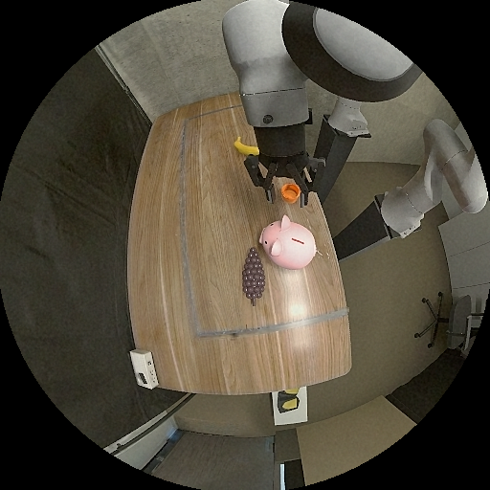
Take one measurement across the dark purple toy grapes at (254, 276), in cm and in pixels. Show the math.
Physical size ≈ 15.8 cm
Endpoints: (254, 246), (254, 306)
Size in pixels = 306 − 246 = 60 px
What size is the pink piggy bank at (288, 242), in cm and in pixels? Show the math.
Physical size ≈ 12.9 cm
Endpoints: (275, 222), (303, 266)
Size in pixels = √((303 − 275)² + (266 − 222)²) = 52 px
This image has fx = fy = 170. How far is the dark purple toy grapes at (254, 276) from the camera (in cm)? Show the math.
Distance from the camera = focal length × physical size ÷ size in pixels = 170 × 15.8 ÷ 60 = 44.8 cm
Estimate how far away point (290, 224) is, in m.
0.39
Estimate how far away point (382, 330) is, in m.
1.05
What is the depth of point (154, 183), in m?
0.64
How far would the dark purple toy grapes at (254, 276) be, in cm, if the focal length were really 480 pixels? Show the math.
Distance from the camera = focal length × physical size ÷ size in pixels = 480 × 15.8 ÷ 60 = 126.4 cm
